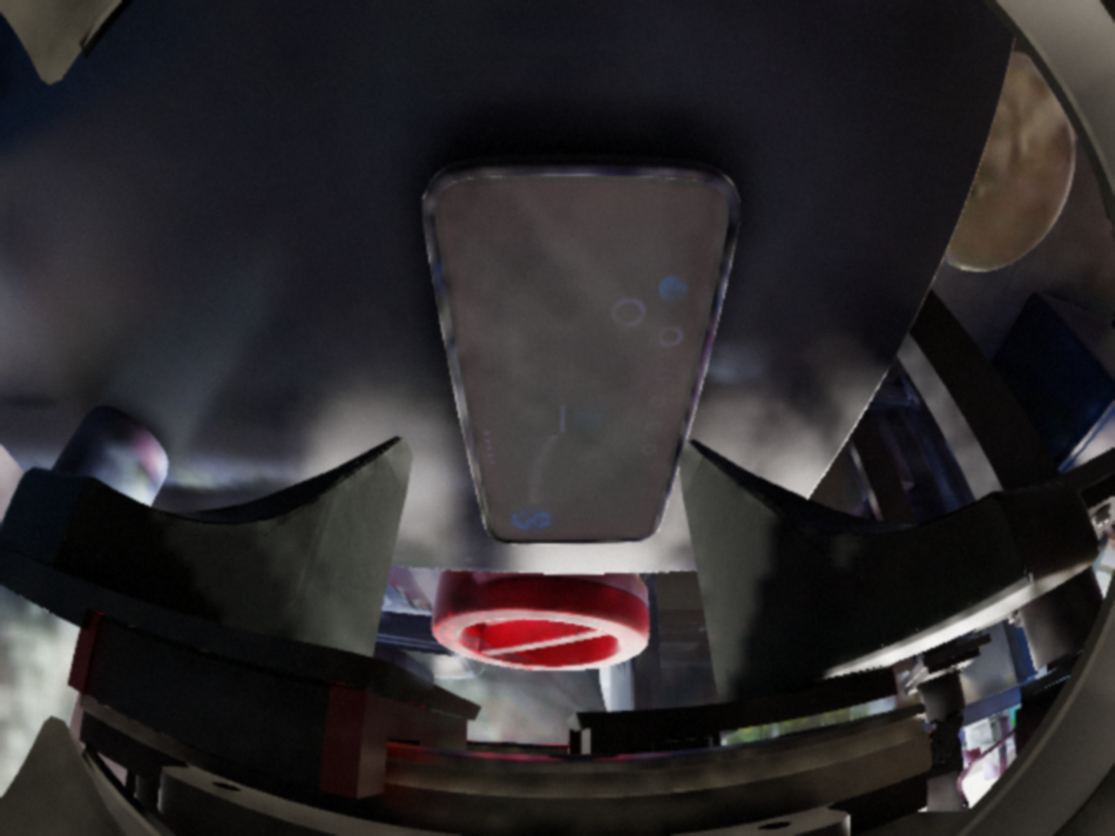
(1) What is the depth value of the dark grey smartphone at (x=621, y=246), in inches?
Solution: 4.5 in
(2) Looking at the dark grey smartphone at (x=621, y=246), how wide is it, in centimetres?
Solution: 7.7 cm
